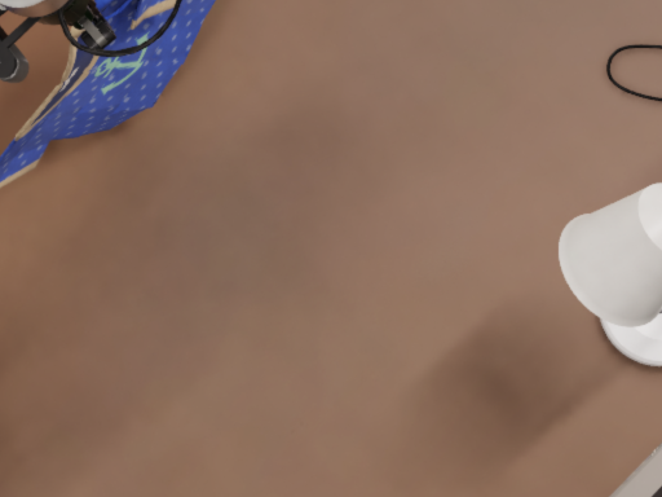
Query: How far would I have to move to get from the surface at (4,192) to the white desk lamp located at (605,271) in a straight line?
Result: 0.74 m
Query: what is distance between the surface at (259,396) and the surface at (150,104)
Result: 0.36 m
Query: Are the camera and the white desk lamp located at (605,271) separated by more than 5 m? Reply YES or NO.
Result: NO
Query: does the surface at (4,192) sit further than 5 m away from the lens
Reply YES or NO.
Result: NO
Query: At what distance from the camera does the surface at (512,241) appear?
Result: 2.58 m
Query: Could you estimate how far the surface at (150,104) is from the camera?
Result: 2.52 m
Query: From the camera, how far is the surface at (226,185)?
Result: 2.57 m
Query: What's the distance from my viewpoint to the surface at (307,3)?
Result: 2.64 m
